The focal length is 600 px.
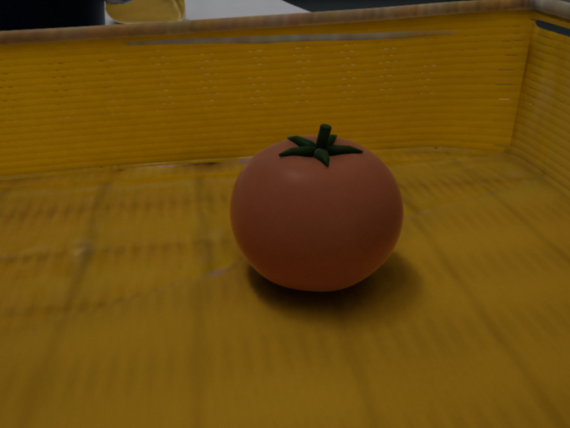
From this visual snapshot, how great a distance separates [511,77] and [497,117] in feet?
0.077

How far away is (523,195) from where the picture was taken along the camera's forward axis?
0.271m

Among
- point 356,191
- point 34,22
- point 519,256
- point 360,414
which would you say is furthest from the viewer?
point 34,22

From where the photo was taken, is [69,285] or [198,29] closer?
[69,285]

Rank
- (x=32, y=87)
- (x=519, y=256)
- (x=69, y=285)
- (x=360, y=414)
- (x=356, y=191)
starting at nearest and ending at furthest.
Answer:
(x=360, y=414), (x=356, y=191), (x=69, y=285), (x=519, y=256), (x=32, y=87)

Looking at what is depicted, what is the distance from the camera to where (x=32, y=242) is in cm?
22.7

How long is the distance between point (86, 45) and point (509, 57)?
21.8 centimetres

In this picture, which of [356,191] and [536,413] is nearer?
[536,413]

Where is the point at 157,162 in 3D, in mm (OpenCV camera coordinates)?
(-63, -26, 296)

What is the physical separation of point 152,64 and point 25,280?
0.129 m

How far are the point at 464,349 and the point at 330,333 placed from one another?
3.9cm

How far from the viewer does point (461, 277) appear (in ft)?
0.691

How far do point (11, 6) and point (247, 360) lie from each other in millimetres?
310

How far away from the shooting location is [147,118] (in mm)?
292

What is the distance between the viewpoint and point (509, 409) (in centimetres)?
15.6

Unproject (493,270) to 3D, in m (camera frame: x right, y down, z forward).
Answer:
(0.075, 0.020, 0.215)

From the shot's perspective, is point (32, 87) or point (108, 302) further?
point (32, 87)

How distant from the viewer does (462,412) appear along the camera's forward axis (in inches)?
6.09

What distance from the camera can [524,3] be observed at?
1.055ft

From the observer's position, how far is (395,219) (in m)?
0.187

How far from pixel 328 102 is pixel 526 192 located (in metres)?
0.106

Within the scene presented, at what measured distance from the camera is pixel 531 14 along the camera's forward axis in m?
0.324

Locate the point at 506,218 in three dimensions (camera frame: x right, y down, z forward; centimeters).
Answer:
(9.3, 0.2, 25.1)
